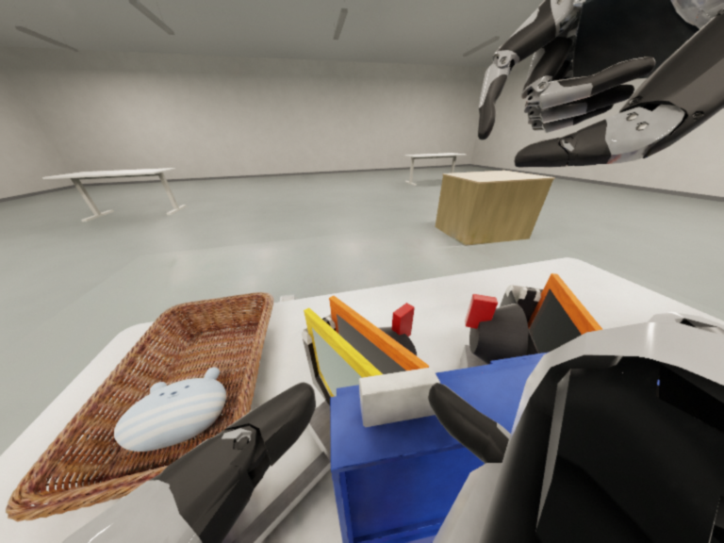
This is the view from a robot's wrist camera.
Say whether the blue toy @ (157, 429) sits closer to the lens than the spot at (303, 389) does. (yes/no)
no
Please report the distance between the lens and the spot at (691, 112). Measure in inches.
3.7 inches
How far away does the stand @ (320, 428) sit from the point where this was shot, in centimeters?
25.4 centimeters
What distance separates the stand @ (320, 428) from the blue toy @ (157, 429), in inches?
7.0 inches
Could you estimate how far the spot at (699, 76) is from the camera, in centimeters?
9.4 centimeters
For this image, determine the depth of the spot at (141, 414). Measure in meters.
0.245 meters
